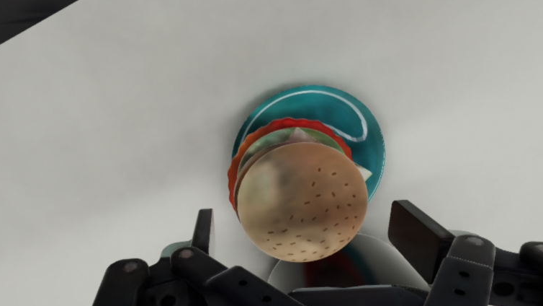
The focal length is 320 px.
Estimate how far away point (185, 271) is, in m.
0.10
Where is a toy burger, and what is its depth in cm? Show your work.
Position in the image: (317, 218)
Endpoints: (237, 202), (367, 202)
Apparent size = 367 − 237 = 130 px
Physical size ≈ 6.5 cm
Distance from the camera = focal length × physical size ÷ apparent size = 320 × 6.5 ÷ 130 = 16.0 cm
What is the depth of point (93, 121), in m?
0.22
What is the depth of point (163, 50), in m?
0.20
